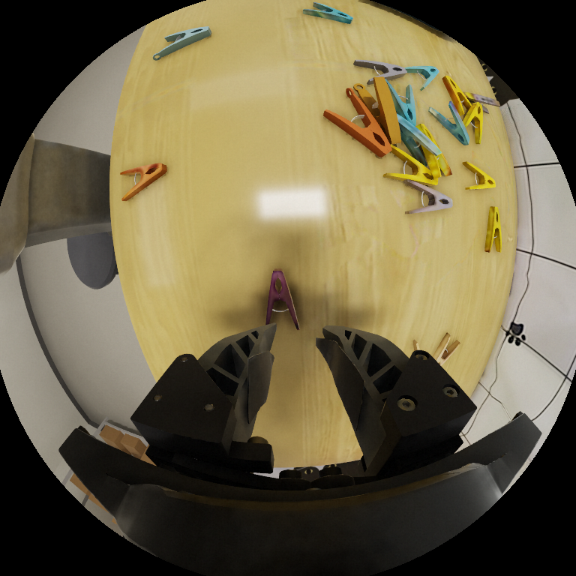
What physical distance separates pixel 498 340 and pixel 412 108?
339 millimetres

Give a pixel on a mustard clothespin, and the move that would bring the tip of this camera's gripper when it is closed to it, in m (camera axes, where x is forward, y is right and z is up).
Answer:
(382, 115), offset (-0.010, 0.069, 0.167)

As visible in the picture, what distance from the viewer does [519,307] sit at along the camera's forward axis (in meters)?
0.156

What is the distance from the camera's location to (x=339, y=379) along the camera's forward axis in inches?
3.05

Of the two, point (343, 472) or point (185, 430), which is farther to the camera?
point (343, 472)

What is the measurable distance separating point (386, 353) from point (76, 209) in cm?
29.3

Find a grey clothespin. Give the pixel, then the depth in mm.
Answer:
(433, 200), 141 mm

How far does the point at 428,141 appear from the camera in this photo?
110mm

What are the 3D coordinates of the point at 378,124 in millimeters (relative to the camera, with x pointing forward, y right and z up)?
(119, 73, 133)

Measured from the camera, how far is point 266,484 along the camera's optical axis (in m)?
0.032

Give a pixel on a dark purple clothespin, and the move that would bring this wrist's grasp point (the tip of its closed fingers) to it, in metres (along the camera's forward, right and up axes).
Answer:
[287, 296], offset (0.045, -0.007, 0.023)

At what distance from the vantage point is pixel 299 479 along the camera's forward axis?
0.034m

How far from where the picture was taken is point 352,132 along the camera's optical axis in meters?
0.127

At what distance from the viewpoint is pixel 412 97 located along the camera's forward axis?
0.107 m

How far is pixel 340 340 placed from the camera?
3.43 inches

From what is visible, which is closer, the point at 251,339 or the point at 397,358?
the point at 397,358

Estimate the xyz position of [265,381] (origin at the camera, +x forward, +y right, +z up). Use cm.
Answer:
(8.1, -1.0, -3.9)

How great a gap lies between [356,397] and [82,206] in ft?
0.952

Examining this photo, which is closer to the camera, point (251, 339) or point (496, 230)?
point (251, 339)

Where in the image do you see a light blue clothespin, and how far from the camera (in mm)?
(411, 133), 115 mm

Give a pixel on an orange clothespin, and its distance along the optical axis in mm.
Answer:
(375, 135), 125 mm

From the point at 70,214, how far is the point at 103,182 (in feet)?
0.222
